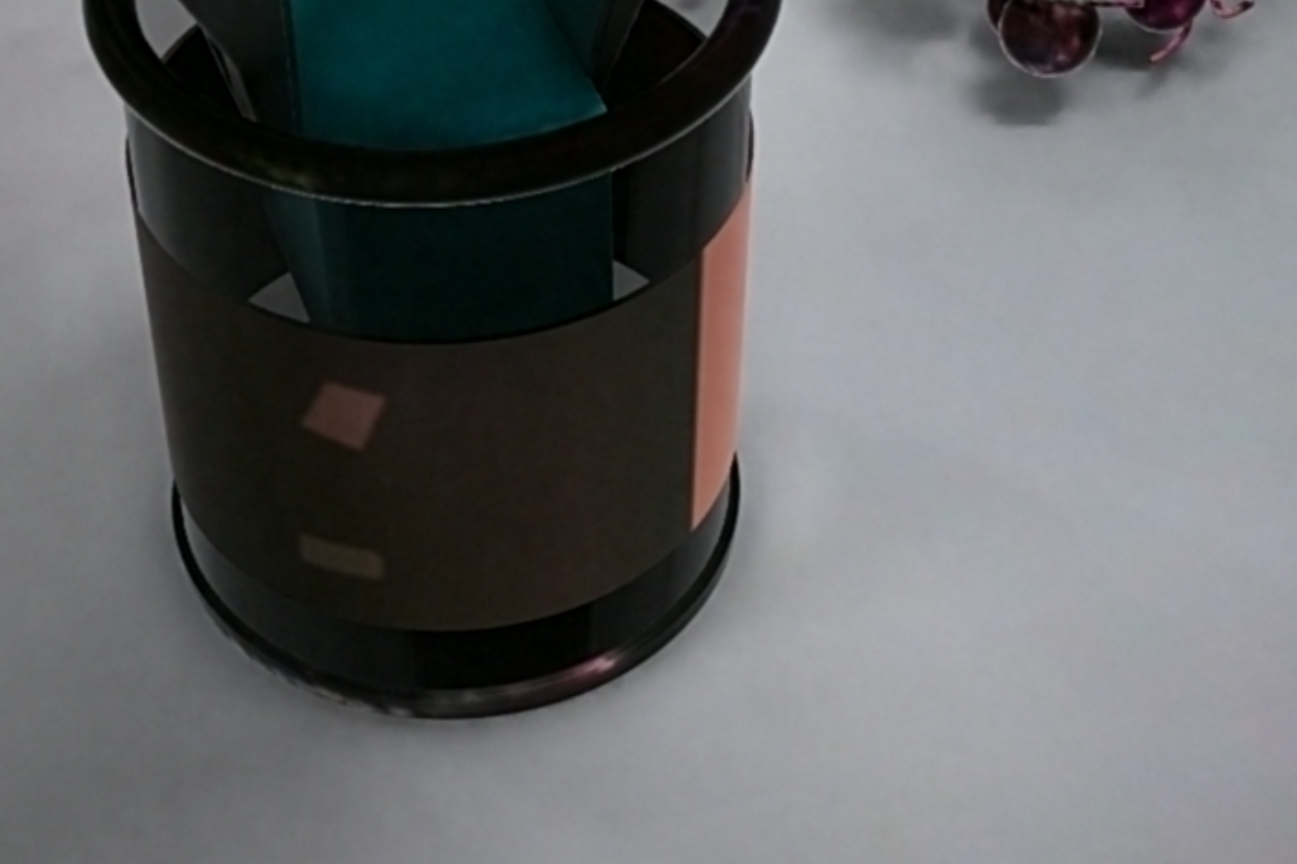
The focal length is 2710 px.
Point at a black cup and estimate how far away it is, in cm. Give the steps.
Position in the image: (332, 352)
Edge pixels: (151, 339), (746, 275)
Size in pixels = sqrt((746 - 151)**2 + (339 - 275)**2) = 598 px
Physical size ~ 7.9 cm
Depth = focal length * physical size / size in pixels = 2710 * 7.9 / 598 = 35.8 cm
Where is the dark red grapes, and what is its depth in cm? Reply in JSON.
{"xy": [1056, 0], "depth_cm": 46.1}
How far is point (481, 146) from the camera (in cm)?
31.5
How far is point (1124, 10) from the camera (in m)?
0.48
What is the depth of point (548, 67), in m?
0.35
